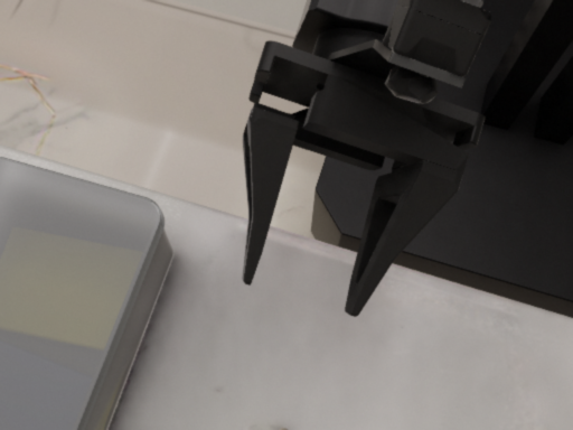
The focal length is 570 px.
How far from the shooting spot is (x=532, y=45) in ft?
2.553

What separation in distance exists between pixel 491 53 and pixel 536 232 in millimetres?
341

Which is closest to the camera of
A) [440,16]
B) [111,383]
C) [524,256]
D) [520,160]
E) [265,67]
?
[440,16]

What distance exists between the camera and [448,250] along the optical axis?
896 mm

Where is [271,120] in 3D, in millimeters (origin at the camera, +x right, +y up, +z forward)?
(-6, 39, 235)

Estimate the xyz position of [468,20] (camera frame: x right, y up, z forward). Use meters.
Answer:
(0.055, 0.058, 0.172)

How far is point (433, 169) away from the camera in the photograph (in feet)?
0.798

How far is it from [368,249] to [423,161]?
59 mm

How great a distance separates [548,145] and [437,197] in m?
0.814

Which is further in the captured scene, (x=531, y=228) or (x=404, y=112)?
(x=531, y=228)

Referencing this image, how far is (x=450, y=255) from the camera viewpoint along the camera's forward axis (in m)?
0.893

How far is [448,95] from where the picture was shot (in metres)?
0.996

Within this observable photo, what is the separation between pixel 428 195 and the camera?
9.69 inches

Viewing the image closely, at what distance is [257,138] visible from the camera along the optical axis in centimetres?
23.7

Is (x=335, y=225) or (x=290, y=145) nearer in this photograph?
(x=290, y=145)

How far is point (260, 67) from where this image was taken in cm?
23.9

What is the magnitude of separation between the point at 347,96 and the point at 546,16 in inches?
23.93

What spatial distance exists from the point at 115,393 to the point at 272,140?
0.206 meters

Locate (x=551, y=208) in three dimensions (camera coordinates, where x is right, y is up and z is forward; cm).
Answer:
(42.5, 1.0, 92.0)

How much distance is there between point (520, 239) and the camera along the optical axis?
0.902 m

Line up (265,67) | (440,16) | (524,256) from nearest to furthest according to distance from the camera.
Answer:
(440,16) → (265,67) → (524,256)

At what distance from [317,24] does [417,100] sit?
9.1cm

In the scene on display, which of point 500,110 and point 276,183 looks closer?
point 276,183
